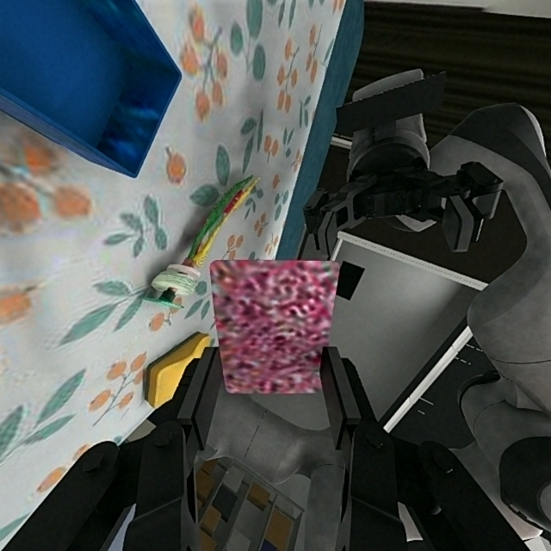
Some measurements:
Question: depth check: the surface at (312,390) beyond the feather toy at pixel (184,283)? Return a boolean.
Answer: False

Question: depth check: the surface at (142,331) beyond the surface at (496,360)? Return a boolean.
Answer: False

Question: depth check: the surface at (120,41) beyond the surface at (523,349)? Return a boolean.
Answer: False

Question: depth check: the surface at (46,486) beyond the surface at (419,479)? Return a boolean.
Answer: True

